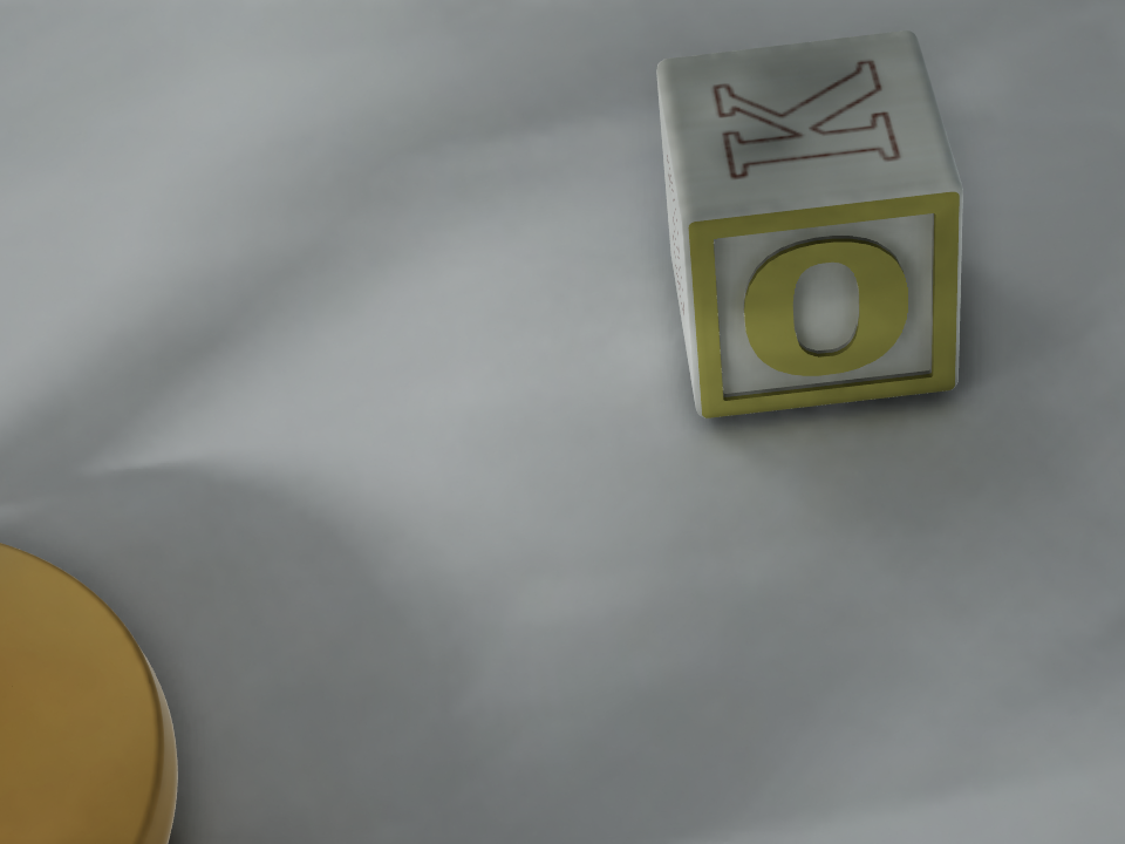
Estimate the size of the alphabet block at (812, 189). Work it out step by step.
Actual size ~ 4.1 cm
Edge pixels: (796, 43), (837, 403)
Apparent size = sqrt((837 - 796)**2 + (403 - 43)**2) = 362 px
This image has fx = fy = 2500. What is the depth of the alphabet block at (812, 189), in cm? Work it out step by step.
Distance = focal length * actual size / apparent size = 2500 * 4.1 / 362 = 28.3 cm
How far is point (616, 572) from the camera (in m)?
0.272
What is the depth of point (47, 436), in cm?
29.7
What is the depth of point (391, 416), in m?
0.294
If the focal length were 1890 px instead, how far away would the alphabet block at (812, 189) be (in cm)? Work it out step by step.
Distance = focal length * actual size / apparent size = 1890 * 4.1 / 362 = 21.4 cm
